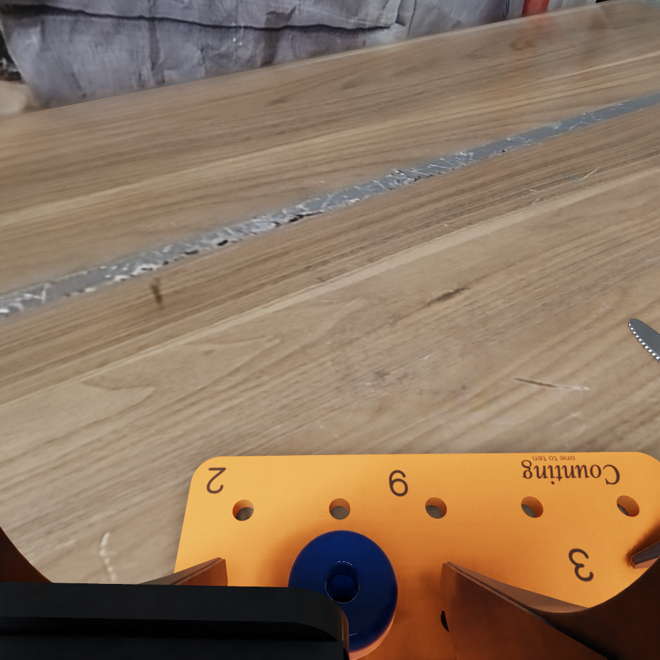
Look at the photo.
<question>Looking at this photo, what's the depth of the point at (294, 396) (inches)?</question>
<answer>9.5 in</answer>
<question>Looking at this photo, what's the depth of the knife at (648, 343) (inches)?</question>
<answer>10.3 in</answer>
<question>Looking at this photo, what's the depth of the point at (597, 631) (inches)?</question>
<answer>2.7 in</answer>
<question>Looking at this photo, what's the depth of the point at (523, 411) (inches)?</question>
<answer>9.3 in</answer>
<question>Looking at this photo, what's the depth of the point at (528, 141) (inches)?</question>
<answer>16.2 in</answer>
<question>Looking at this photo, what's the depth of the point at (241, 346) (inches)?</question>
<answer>10.3 in</answer>
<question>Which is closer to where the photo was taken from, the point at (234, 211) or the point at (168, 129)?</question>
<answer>the point at (234, 211)</answer>
